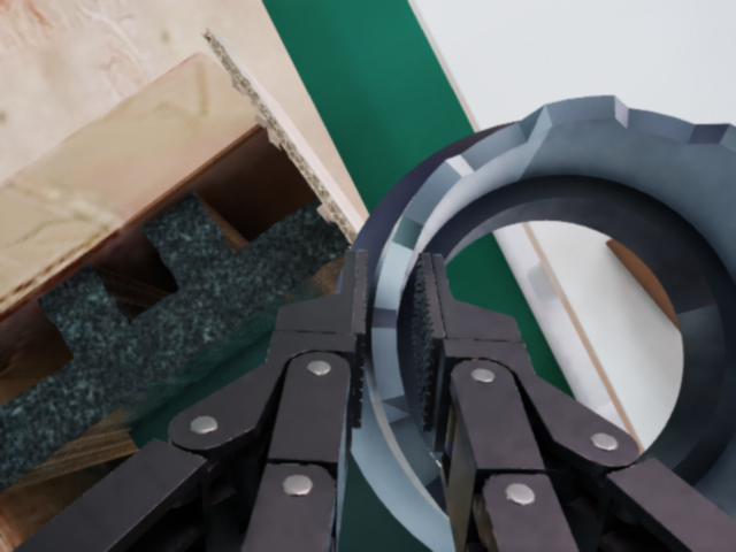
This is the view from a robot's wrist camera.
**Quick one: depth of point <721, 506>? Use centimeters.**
15.3 centimeters

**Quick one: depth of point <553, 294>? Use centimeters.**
106.7 centimeters

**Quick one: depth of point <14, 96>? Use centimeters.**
110.1 centimeters

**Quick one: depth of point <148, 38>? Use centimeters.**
110.7 centimeters

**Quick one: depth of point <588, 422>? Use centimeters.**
11.0 centimeters

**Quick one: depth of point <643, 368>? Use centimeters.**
49.8 centimeters

